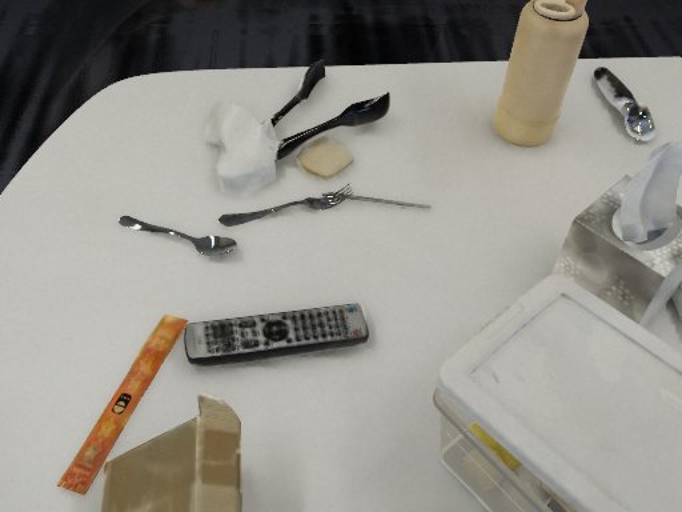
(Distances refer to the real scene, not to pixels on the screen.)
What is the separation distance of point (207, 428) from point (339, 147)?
20.58 inches

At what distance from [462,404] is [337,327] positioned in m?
0.210

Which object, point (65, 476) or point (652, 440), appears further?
point (65, 476)

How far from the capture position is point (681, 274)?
31.19 inches

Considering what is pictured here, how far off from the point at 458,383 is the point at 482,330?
0.231 feet

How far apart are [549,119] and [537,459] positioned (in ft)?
1.901

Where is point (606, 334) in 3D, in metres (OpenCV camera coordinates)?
(0.259, 0.076, 0.677)

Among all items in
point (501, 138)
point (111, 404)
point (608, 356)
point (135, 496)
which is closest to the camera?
point (135, 496)

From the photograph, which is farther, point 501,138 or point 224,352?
point 501,138

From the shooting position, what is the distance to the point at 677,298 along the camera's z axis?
84.7 centimetres

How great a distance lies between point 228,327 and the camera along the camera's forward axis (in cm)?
77.8

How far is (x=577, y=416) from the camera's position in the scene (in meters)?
0.610

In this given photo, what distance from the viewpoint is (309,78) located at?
110.5 centimetres

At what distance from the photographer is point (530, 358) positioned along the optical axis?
65.1cm

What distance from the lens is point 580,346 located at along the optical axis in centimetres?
66.5

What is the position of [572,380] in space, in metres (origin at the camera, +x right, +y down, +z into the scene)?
(0.212, 0.114, 0.636)

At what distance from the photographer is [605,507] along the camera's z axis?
0.550 metres
